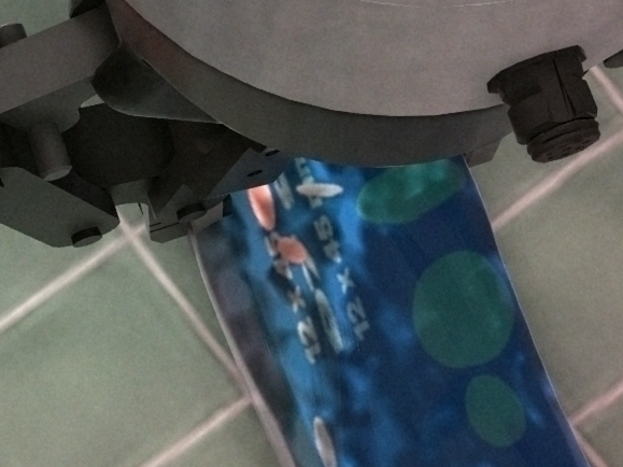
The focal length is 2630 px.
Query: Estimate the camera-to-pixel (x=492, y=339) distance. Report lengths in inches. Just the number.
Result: 17.9
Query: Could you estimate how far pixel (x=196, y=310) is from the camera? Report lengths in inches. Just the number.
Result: 19.5
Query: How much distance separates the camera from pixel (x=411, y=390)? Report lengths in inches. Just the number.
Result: 17.7
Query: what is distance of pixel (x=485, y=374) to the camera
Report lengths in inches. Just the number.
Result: 17.8
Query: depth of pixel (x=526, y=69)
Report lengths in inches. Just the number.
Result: 11.4
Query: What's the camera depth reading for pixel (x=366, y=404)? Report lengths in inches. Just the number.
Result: 17.7
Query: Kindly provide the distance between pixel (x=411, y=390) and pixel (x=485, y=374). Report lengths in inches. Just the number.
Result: 0.5
